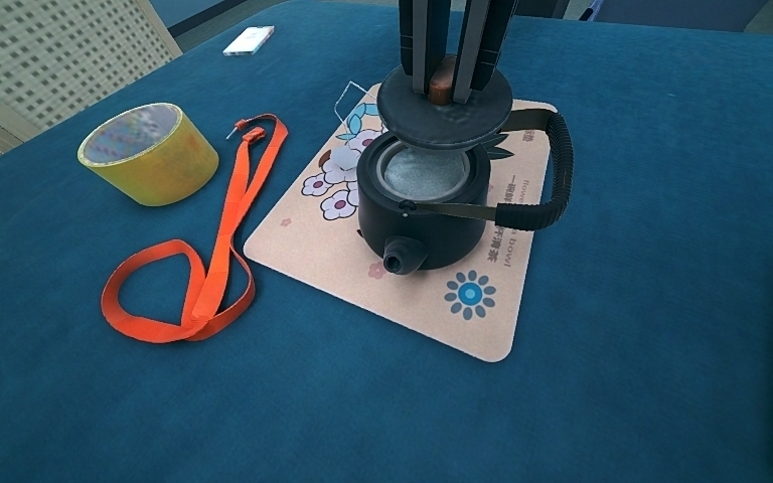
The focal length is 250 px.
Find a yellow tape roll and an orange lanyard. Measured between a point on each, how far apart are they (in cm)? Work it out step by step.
Yellow tape roll: pixel (138, 164), depth ≈ 21.0 cm
Orange lanyard: pixel (194, 313), depth ≈ 17.1 cm
Difference in the image plane ≈ 13.5 cm
Depth difference = 21.0 - 17.1 = 3.9 cm
Straight-line distance = √(difference in the image plane² + depth difference²) = √(13.5² + 3.9²) = 14.1 cm
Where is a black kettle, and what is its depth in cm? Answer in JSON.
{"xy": [440, 230], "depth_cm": 14.3}
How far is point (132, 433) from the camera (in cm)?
14.9
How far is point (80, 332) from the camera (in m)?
0.19
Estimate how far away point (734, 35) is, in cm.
29.6
